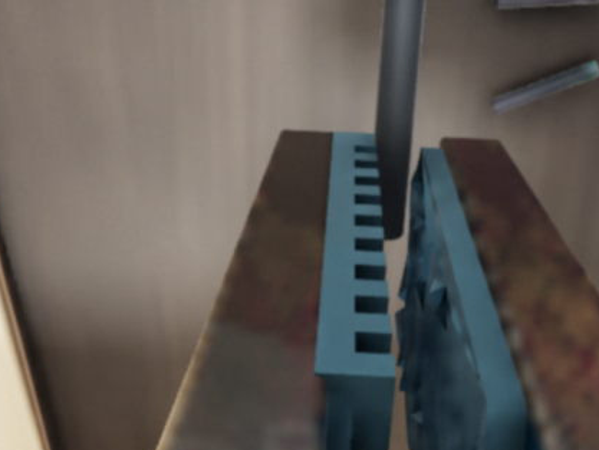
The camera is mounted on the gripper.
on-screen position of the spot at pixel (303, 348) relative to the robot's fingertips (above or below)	below
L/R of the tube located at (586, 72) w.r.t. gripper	right
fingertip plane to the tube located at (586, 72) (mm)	95
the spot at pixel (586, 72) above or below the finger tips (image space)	above
